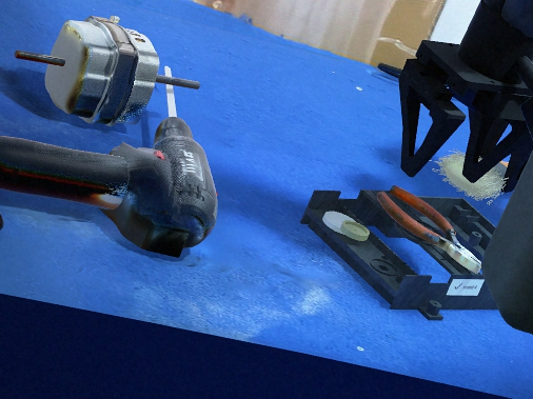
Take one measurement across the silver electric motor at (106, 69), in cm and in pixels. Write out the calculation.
Real size ≈ 9.0 cm
Edge pixels: (68, 113), (138, 33)
Size in the image = √((138 - 68)² + (113 - 33)²) = 106 px
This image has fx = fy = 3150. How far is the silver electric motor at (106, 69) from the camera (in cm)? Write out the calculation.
Distance = focal length × real size / size in the image = 3150 × 9.0 / 106 = 267.5 cm
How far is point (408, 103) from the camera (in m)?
2.46
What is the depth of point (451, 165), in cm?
264.2
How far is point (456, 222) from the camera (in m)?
2.61
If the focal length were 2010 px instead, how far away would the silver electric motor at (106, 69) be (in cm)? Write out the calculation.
Distance = focal length × real size / size in the image = 2010 × 9.0 / 106 = 170.7 cm
